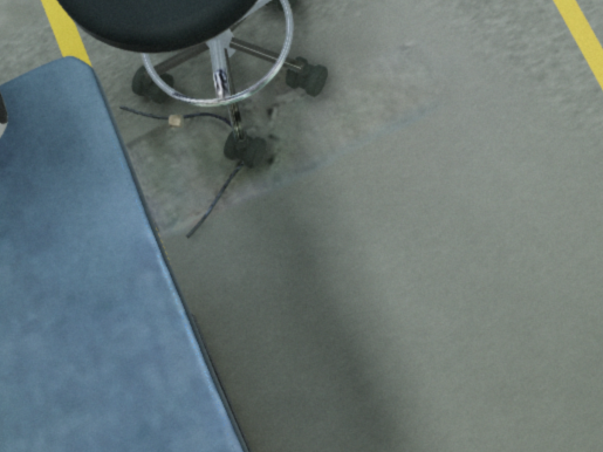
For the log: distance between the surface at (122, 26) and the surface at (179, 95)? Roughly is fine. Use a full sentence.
The real-world distance between the surface at (122, 26) and the surface at (179, 95) is approximately 0.3 m.
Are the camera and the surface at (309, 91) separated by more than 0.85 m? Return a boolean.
true
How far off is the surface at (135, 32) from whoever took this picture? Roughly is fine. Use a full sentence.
From the look of it, the surface at (135, 32) is 1.4 m from the camera.
